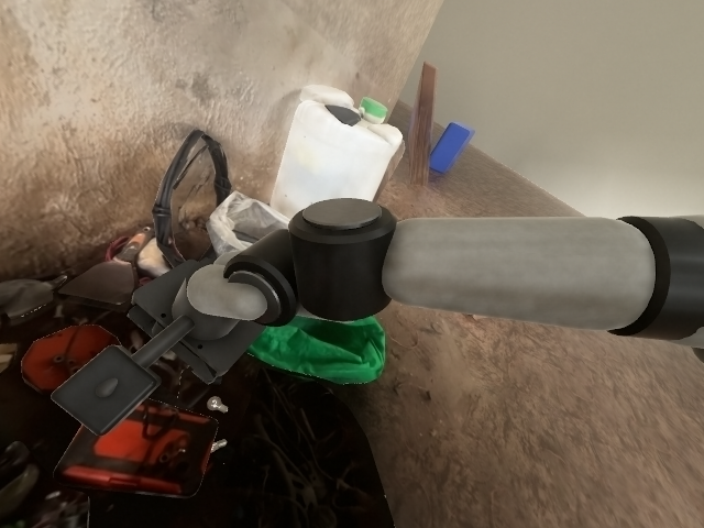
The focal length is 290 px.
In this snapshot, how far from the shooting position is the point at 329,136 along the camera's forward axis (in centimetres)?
60.8

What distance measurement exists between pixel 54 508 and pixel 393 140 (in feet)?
2.434

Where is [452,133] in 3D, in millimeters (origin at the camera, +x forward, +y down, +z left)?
(1783, -796, -614)

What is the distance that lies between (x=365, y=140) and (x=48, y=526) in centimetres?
67.3

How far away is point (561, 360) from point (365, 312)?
108.0cm

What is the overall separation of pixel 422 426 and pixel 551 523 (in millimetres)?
288

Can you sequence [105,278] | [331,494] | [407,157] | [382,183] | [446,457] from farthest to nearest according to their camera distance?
[407,157] → [382,183] → [446,457] → [105,278] → [331,494]

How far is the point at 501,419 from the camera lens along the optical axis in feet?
2.219

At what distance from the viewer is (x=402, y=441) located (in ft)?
1.778

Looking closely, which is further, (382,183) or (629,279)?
(382,183)

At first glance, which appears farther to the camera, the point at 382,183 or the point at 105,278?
the point at 382,183

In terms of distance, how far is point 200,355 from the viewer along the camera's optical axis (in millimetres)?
248

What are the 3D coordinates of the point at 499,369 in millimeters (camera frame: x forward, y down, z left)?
(801, 288, -406)

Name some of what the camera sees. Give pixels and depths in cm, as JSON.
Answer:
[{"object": "flared grey blade", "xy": [112, 274], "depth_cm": 48.6}]

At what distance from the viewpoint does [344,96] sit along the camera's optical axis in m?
0.724

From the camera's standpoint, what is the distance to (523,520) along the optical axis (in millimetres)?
530

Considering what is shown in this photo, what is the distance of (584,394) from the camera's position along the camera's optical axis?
0.879 meters

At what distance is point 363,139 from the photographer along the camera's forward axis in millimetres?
605
